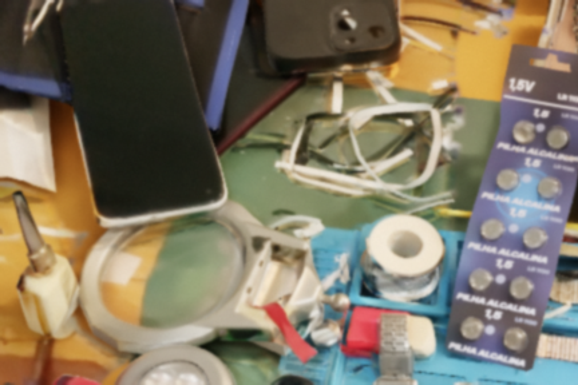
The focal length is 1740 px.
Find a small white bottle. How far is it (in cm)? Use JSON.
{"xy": [52, 304], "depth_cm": 93.1}
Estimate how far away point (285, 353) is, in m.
0.919
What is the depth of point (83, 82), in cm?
100.4
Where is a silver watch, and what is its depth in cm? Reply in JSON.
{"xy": [395, 326], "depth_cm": 91.5}
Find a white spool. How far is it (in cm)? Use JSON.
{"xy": [402, 270], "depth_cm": 92.5}
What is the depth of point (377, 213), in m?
0.993
